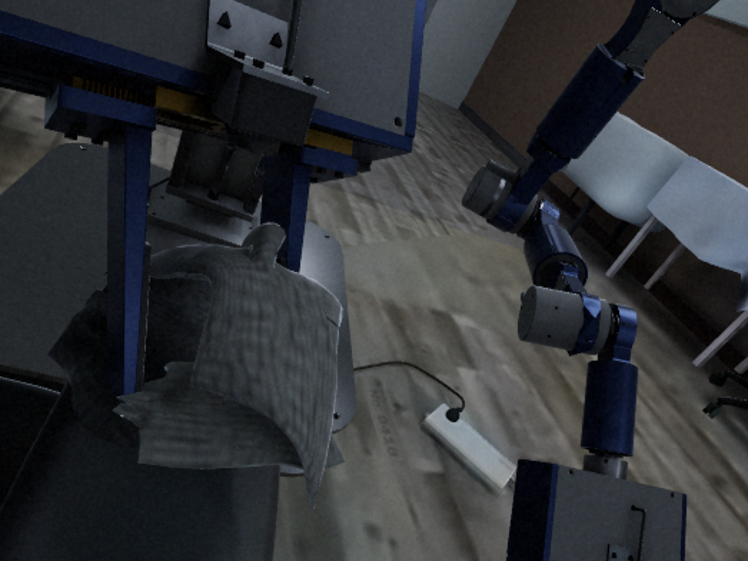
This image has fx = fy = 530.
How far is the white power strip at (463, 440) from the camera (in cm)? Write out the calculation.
Real size ≈ 23.9 cm
Edge pixels: (433, 410), (506, 483)
Size in pixels = √((506 − 433)² + (483 − 410)²) = 103 px
Distance from the camera = focal length × real size / size in pixels = 530 × 23.9 / 103 = 123.0 cm
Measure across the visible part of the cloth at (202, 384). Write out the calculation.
Real size ≈ 8.3 cm
Edge pixels: (179, 467), (242, 243)
Size in pixels = √((242 − 179)² + (467 − 243)²) = 233 px
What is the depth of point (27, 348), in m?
0.552
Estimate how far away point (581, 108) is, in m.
0.604
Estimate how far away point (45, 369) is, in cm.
54.1
